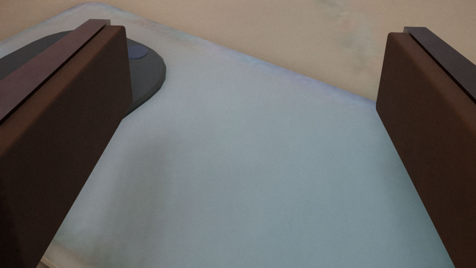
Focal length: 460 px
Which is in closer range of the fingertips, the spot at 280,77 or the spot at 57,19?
spot at 280,77
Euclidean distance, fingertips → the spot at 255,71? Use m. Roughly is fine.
0.04
